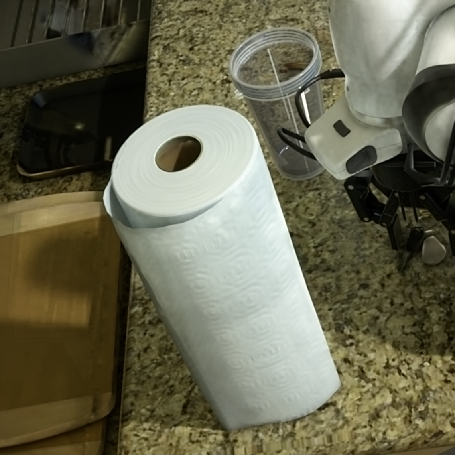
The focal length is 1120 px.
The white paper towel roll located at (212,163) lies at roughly 37 inches from the camera.
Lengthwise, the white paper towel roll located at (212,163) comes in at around 12 inches.
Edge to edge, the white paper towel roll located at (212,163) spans 5 inches.
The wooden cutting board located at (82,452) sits 49 inches from the camera.
